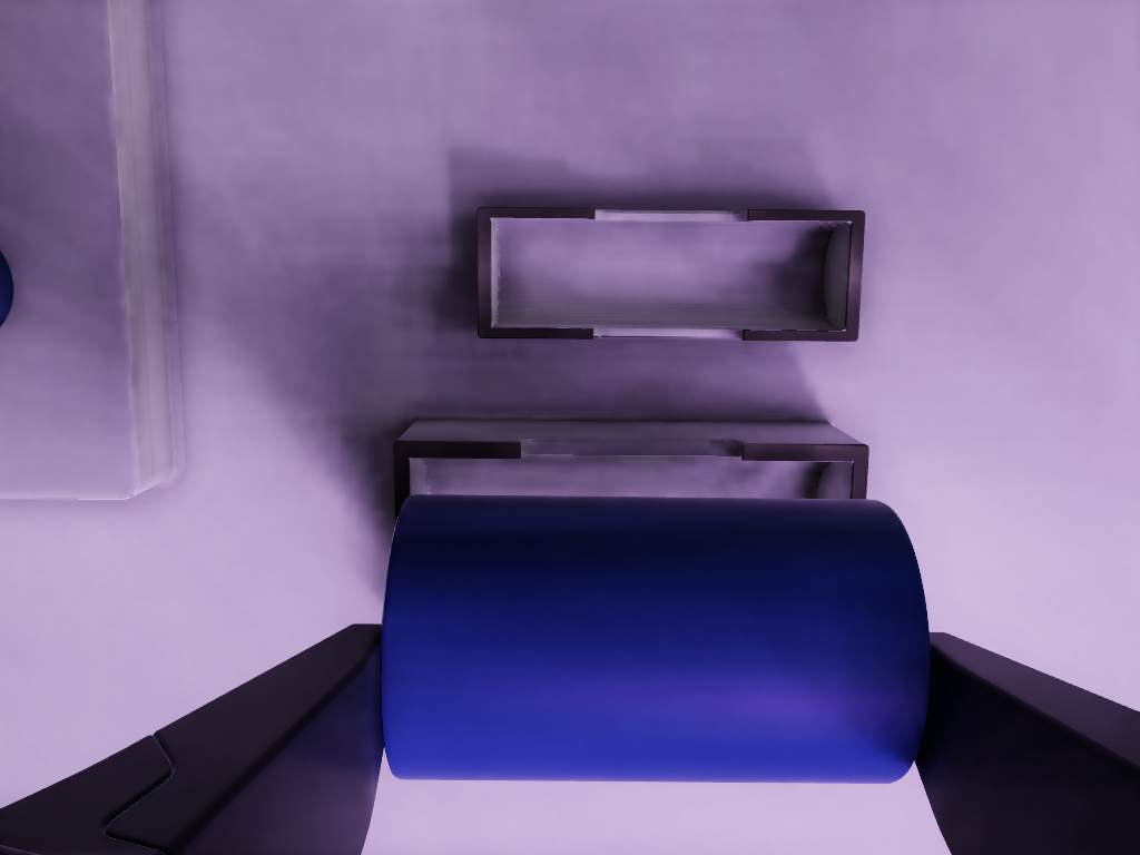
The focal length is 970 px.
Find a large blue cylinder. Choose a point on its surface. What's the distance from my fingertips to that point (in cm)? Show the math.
Where the fingertips would meet: at (635, 674), depth ≈ 11.1 cm
Large blue cylinder: at (487, 589), depth ≈ 10.2 cm
Forward = object depth - fingertip depth = 10.2 - 11.1 = -0.9 cm
Right of the fingertips ≈ -1.6 cm
Down from the fingertips ≈ -1.1 cm
Distance = sqrt(forward^2 + right^2 + down^2) = sqrt((-0.9)^2 + (-1.6)^2 + (-1.1)^2) = 2.1 cm
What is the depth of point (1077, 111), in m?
0.147
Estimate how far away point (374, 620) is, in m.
0.159
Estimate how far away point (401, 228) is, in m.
0.149
